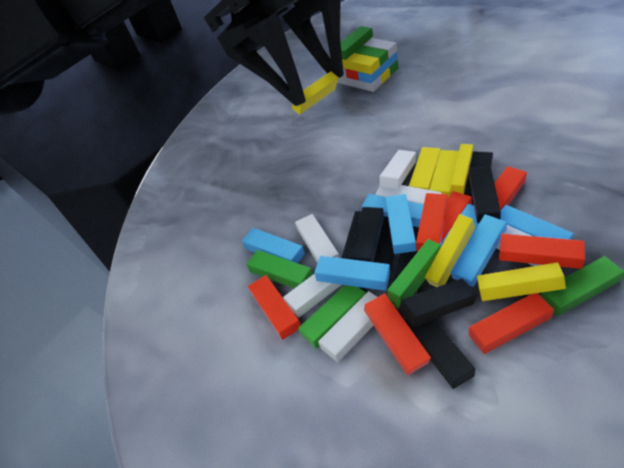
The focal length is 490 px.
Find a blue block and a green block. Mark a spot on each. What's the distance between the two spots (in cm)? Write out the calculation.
Blue block: at (478, 254), depth ~ 34.0 cm
Green block: at (280, 268), depth ~ 37.5 cm
Difference in the image plane ~ 14.0 cm
Depth difference = 37.5 - 34.0 = 3.5 cm
Distance = sqrt(difference in the image plane**2 + depth difference**2) = sqrt(14.0**2 + 3.5**2) = 14.4 cm
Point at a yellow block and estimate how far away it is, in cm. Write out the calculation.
Location: (331, 79)
Edge pixels: (292, 108), (337, 76)
Size in pixels = sqrt((337 - 292)**2 + (108 - 76)**2) = 55 px
Physical size ~ 5.4 cm
Depth = focal length * physical size / size in pixels = 490 * 5.4 / 55 = 48.1 cm
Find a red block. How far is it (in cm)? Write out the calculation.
Location: (376, 311)
Edge pixels: (373, 299), (419, 368)
Size in pixels = sqrt((419 - 373)**2 + (368 - 299)**2) = 83 px
Physical size ~ 5.2 cm
Depth = focal length * physical size / size in pixels = 490 * 5.2 / 83 = 30.7 cm
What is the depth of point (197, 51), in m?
0.81
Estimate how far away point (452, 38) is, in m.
0.57
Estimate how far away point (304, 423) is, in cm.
30.2
